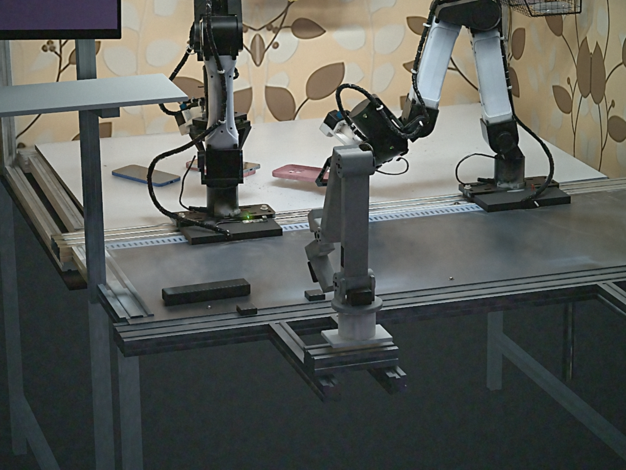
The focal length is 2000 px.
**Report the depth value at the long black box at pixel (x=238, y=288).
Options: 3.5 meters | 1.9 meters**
3.5 meters

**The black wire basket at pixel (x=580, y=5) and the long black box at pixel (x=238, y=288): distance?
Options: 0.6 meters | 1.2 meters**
1.2 meters

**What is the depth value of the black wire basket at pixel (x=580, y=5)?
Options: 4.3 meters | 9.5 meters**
4.3 meters

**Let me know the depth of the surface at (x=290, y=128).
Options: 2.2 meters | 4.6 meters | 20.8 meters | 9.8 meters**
4.6 meters

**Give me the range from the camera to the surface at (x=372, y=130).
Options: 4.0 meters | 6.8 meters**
4.0 meters

